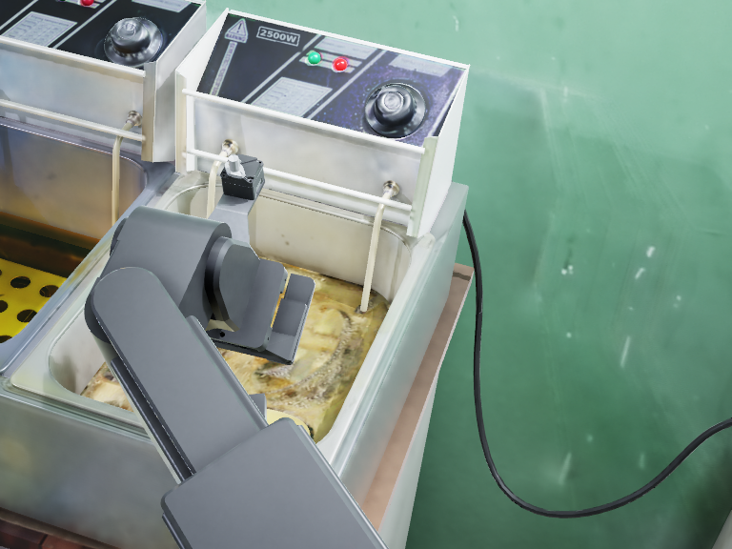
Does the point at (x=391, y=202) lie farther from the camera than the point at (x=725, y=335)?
no

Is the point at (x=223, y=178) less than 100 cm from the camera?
yes

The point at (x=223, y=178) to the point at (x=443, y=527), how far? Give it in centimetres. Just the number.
116.1

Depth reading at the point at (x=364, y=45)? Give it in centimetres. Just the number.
103.2

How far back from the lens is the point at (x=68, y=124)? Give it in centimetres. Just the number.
111.6

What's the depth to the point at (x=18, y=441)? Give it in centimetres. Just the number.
86.9

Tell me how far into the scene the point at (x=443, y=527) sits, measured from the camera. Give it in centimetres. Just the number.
180.4

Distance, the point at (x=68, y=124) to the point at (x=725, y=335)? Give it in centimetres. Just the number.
86.1

